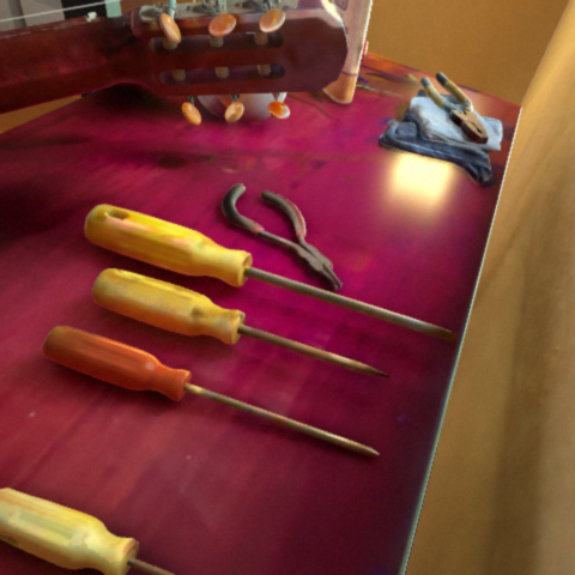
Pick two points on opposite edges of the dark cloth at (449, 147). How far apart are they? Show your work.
True span ≈ 12.2 cm
Opposite edges: (392, 123), (489, 165)
Span in pixels = √((489 − 392)² + (165 − 123)²) = 106 px
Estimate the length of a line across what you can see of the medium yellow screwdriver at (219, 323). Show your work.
True span ≈ 18.0 cm
Opposite edges: (94, 282), (376, 376)
Span in pixels = √((376 − 94)² + (376 − 282)²) = 297 px
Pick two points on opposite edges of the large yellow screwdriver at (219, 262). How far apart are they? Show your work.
True span ≈ 26.2 cm
Opposite edges: (86, 218), (454, 341)
Span in pixels = √((454 − 86)² + (341 − 218)²) = 388 px
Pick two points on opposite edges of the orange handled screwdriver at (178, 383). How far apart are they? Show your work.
True span ≈ 18.7 cm
Opposite edges: (45, 339), (372, 448)
Span in pixels = √((372 − 45)² + (448 − 339)²) = 345 px
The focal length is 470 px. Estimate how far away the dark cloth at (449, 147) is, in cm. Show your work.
Depth = focal length × true span ÷ span in pixels = 470 × 12.2 ÷ 106 = 54.1 cm
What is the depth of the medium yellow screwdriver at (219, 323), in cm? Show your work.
Depth = focal length × true span ÷ span in pixels = 470 × 18.0 ÷ 297 = 28.5 cm
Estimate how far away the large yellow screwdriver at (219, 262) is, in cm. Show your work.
Depth = focal length × true span ÷ span in pixels = 470 × 26.2 ÷ 388 = 31.7 cm
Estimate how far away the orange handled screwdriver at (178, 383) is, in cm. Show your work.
Depth = focal length × true span ÷ span in pixels = 470 × 18.7 ÷ 345 = 25.5 cm
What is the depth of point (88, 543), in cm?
19.4
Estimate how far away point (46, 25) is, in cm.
33.1
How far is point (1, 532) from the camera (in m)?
0.194
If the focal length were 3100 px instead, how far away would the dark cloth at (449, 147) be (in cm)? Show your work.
Depth = focal length × true span ÷ span in pixels = 3100 × 12.2 ÷ 106 = 356.8 cm
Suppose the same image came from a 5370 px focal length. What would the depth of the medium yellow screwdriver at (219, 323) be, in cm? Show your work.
Depth = focal length × true span ÷ span in pixels = 5370 × 18.0 ÷ 297 = 325.5 cm
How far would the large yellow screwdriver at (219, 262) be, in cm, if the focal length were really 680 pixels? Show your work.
Depth = focal length × true span ÷ span in pixels = 680 × 26.2 ÷ 388 = 45.9 cm
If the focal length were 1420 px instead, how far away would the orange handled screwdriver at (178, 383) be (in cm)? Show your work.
Depth = focal length × true span ÷ span in pixels = 1420 × 18.7 ÷ 345 = 77.0 cm
